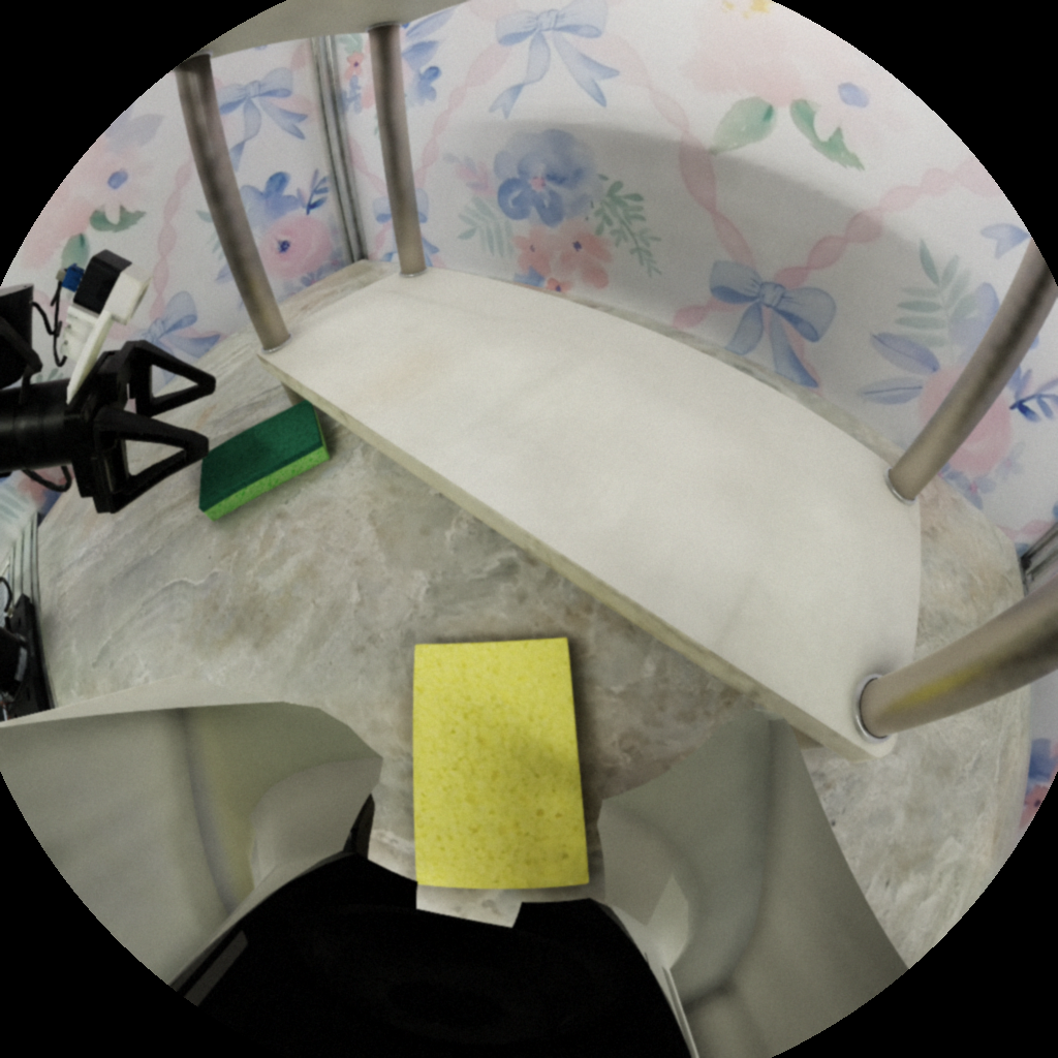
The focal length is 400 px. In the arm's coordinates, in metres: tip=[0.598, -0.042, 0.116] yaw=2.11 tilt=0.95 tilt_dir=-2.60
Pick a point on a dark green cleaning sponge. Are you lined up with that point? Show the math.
Dark green cleaning sponge: at (236, 484)
Going straight down, the gripper lands at: (520, 794)
Error right in the picture ≈ -0.217 m
Error up in the picture ≈ 0.179 m
Picture right, in the arm's axes = (cos(yaw), sin(yaw)) = (cos(2.11), sin(2.11)) = (-0.513, 0.858)
Picture up, in the arm's axes = (-sin(yaw), cos(yaw)) = (-0.858, -0.513)
Move = error right × picture right + error up × picture up = -0.217 × (-0.513, 0.858) + 0.179 × (-0.858, -0.513) = (-0.042, -0.278) m
New position = tip + move = (0.598, -0.042) + (-0.042, -0.278) = (0.556, -0.320) m
Length of the move = √((-0.042)² + (-0.278)²) = 0.281 m
Lined up (within 0.02 m)? 0.281 ≥ 0.02, so no
